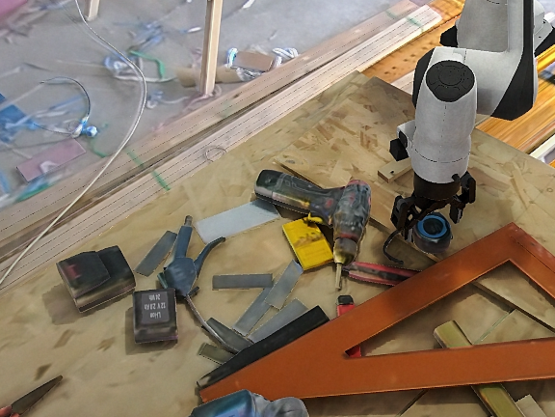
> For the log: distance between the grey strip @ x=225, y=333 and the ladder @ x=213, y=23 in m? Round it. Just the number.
1.6
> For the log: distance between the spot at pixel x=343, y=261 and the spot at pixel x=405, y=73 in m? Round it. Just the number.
1.7
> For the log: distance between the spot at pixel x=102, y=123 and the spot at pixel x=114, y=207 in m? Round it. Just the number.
0.4
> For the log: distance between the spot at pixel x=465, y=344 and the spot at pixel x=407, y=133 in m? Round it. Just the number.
0.3
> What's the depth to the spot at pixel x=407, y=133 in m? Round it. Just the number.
1.3
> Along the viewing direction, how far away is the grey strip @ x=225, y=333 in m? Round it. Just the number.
1.3
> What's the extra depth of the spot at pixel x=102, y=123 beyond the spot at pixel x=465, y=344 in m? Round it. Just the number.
1.6
